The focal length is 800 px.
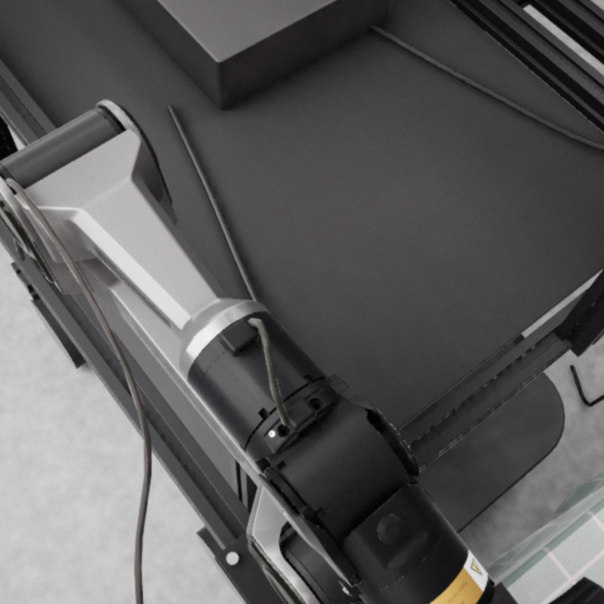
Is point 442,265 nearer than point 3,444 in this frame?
Yes

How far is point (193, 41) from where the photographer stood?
0.767 metres

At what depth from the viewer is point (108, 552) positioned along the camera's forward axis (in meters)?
1.271

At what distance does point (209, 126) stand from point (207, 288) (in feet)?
1.366

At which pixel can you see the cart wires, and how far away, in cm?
(538, 118), 82.0 cm

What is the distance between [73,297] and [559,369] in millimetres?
1027

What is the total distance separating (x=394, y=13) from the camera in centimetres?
88.8

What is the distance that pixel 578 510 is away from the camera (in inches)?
24.63

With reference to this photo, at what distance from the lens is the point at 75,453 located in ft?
4.399

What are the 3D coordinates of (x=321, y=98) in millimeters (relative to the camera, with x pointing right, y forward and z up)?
(20, 827, 210)

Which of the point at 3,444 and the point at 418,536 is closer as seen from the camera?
the point at 418,536

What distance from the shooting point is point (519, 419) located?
120.0 centimetres

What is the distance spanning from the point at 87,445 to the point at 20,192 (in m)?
0.972

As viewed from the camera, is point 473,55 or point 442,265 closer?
point 442,265

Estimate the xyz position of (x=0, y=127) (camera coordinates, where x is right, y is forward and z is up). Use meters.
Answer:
(-0.398, 1.055, 0.231)

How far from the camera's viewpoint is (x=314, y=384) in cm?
39.0

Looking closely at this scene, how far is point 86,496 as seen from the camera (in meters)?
1.309

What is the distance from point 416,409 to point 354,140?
0.942 ft
